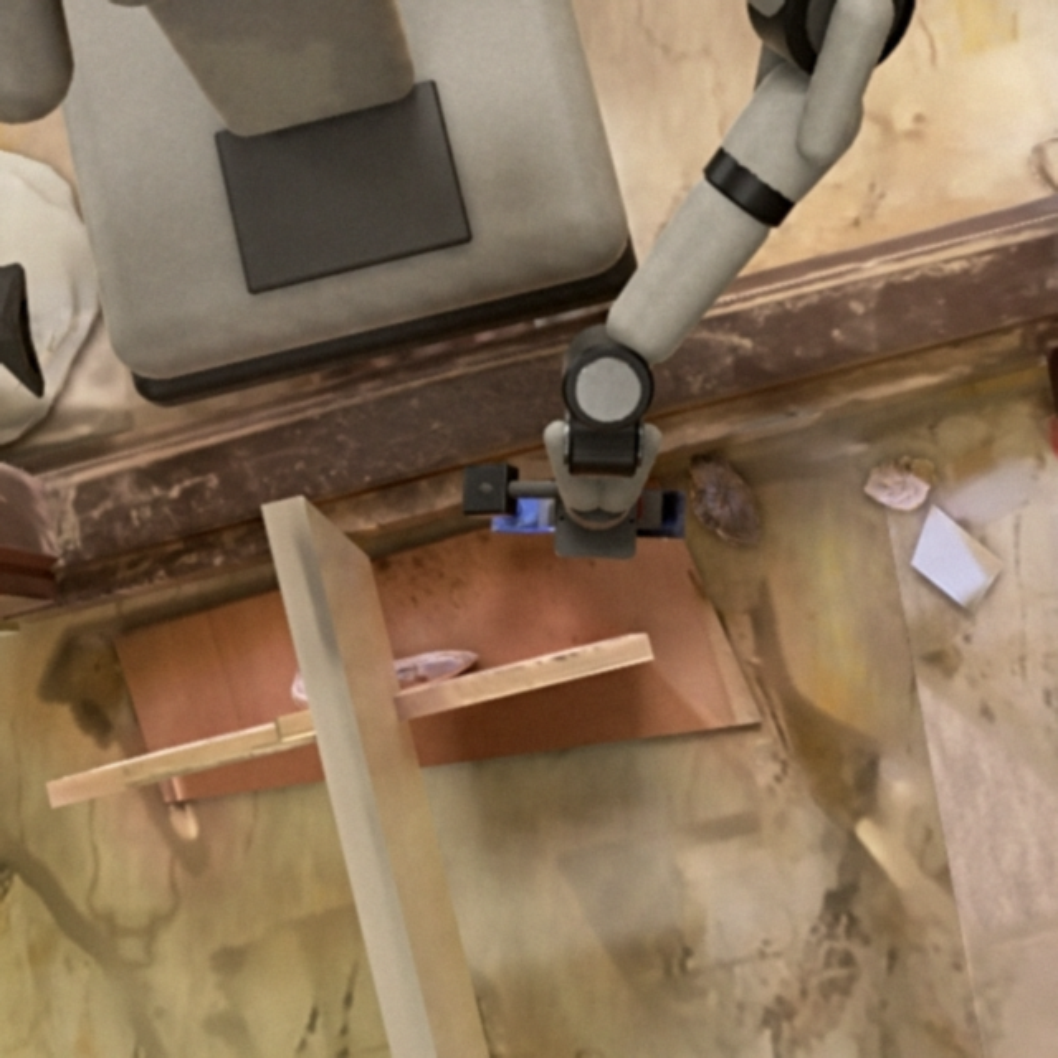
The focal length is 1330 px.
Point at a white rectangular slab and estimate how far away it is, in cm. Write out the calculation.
Position in the image: (941, 552)
Edge pixels: (921, 533), (988, 588)
Size in pixels = sqrt((988 - 921)**2 + (588 - 533)**2) = 87 px
Real size ~ 8.1 cm
Depth = focal length * real size / size in pixels = 1330 * 8.1 / 87 = 123.8 cm
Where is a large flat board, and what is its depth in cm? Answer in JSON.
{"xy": [417, 986], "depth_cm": 58.7}
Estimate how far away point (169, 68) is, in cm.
117.5
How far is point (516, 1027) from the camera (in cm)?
126.9
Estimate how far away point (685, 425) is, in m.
1.250
